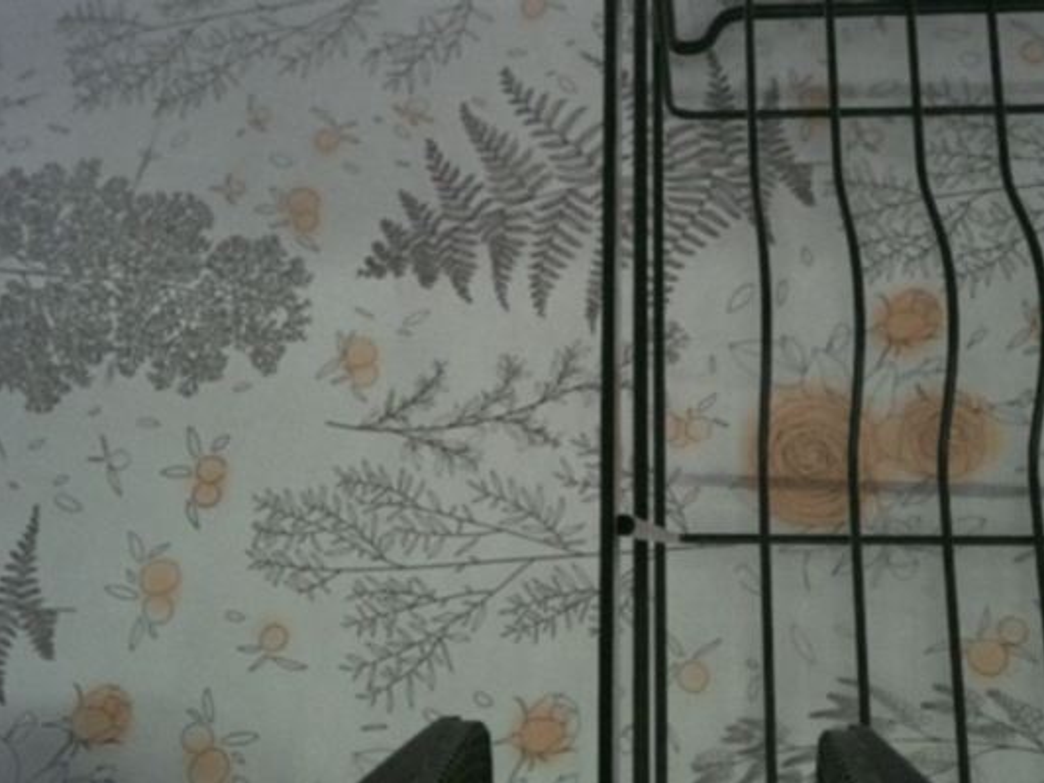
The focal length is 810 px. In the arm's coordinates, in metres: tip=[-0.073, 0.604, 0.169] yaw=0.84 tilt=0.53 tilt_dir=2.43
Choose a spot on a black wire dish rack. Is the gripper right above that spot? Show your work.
Black wire dish rack: at (660, 52)
Spot straight below the gripper: (655, 655)
Offset right in the picture ~ 0.002 m
Offset up in the picture ~ 0.157 m
Picture right, in the arm's axes = (cos(yaw), sin(yaw)) = (cos(0.84), sin(0.84)) = (0.667, 0.745)
Picture up, in the arm's axes = (-sin(yaw), cos(yaw)) = (-0.745, 0.667)
Move = offset right * picture right + offset up * picture up = 0.002 * (0.667, 0.745) + 0.157 * (-0.745, 0.667) = (-0.116, 0.106) m
Goal = tip + move = (-0.073, 0.604) + (-0.116, 0.106) = (-0.189, 0.710) m
Length of the move = sqrt((-0.116)**2 + 0.106**2) = 0.157 m
Lined up (within 0.02 m)? 0.157 >= 0.02, so no
